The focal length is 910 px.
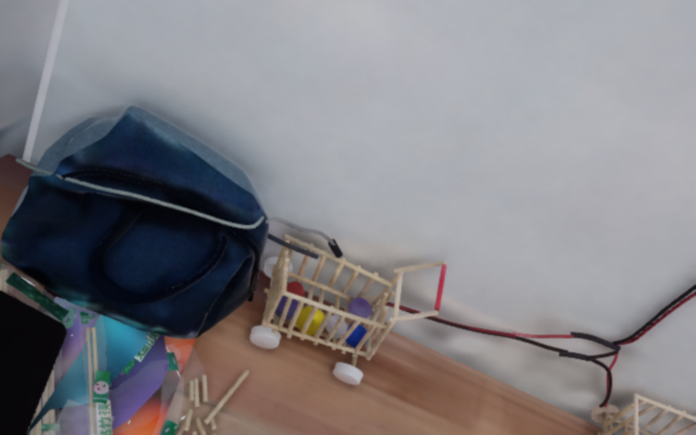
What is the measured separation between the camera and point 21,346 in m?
0.82

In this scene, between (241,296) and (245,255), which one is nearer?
(245,255)

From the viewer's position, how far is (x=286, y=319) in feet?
3.04

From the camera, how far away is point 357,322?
2.904 feet

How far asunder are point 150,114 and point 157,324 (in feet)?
0.67

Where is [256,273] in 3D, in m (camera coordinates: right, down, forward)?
(-0.089, 0.054, 0.879)

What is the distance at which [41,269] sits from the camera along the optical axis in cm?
85.0

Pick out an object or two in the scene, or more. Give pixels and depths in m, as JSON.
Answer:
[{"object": "packaging", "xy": [144, 406], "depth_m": 0.839}, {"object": "coloured sheets", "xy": [125, 351], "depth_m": 0.864}]

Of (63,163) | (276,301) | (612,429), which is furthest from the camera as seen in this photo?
(612,429)

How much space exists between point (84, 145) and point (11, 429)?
25.2cm

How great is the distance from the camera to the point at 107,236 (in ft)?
2.70

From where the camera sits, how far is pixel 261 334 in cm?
91.4

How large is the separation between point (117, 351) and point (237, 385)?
122 millimetres

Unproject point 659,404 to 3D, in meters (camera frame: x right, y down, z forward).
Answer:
(0.345, 0.206, 1.004)

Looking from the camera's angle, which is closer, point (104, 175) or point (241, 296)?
point (104, 175)

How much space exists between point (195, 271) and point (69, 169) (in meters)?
0.15

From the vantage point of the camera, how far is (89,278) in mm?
854

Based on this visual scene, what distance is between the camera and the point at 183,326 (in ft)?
2.87
